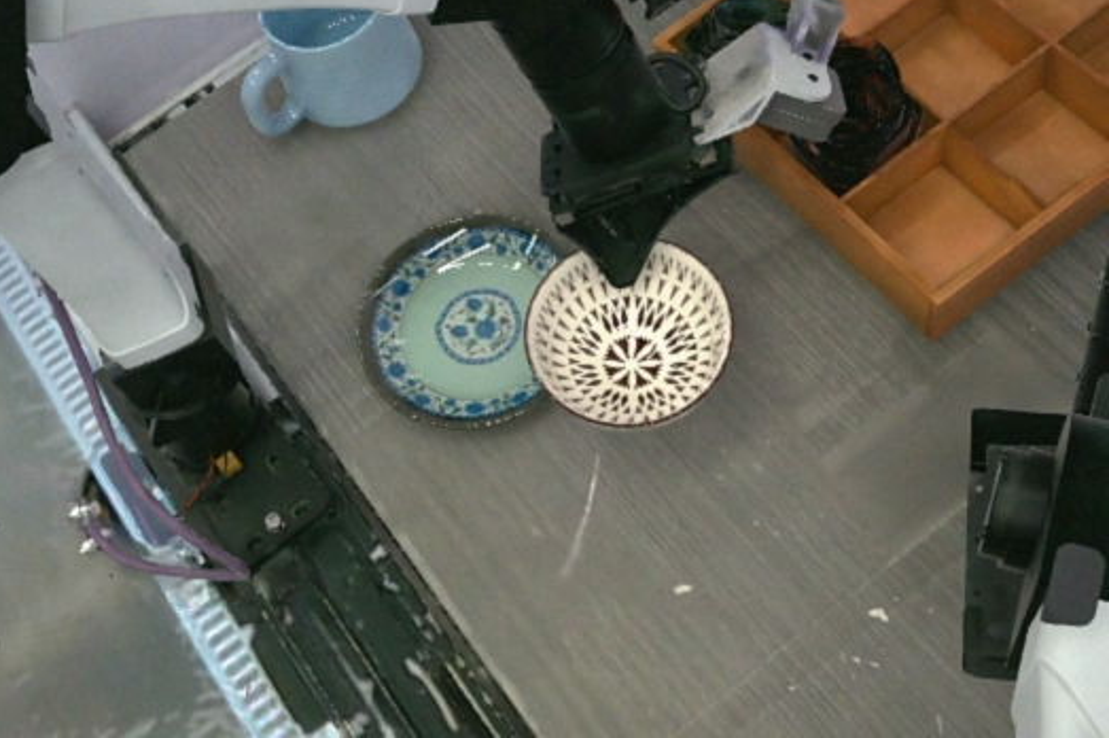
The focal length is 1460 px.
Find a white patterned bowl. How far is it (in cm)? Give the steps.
Pixel: (647, 331)
Endpoints: (526, 351), (735, 324)
Span in the image = √((735 − 526)² + (351 − 324)²) = 211 px
Physical span ≈ 11.5 cm
Distance from the camera = focal length × physical span ÷ span in the image = 1460 × 11.5 ÷ 211 = 79.6 cm
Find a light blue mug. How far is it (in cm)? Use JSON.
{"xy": [346, 49], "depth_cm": 98.1}
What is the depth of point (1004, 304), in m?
0.877
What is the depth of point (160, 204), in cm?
106.0
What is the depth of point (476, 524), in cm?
89.0
